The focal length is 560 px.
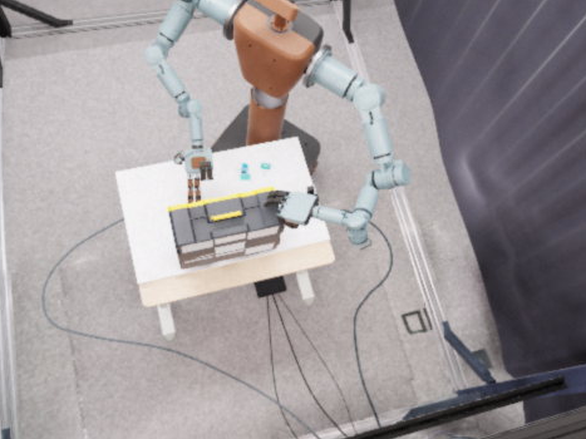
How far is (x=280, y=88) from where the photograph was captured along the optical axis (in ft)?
6.784

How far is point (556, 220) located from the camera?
241.1 centimetres

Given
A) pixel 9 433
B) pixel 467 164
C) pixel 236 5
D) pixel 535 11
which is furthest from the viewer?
pixel 467 164

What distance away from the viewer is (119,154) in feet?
10.108

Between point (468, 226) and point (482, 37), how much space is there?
1013 mm

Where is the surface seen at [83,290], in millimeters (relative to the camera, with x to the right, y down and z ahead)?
(-1034, 350, 2801)

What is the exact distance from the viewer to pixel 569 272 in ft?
7.724

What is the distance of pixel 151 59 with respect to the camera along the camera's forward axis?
6.967ft

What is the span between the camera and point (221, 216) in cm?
198.3

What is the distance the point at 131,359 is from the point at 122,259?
505 millimetres

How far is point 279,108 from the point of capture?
2.302 metres

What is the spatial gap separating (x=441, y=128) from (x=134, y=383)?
7.148ft

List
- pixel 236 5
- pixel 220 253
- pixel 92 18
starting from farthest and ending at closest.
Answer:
1. pixel 92 18
2. pixel 220 253
3. pixel 236 5

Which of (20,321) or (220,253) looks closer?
(220,253)

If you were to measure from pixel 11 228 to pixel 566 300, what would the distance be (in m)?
2.640

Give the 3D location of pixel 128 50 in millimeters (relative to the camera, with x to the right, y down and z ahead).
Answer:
(-971, -997, 3324)

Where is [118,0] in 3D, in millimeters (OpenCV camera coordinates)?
(-1068, -1342, 3443)

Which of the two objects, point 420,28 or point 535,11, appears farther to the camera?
point 420,28

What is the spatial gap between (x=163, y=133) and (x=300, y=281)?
113.2 centimetres

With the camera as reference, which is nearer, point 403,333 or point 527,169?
point 527,169

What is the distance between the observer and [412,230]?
10.196ft

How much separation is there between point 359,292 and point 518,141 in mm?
1086

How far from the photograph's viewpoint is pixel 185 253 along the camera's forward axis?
6.768ft
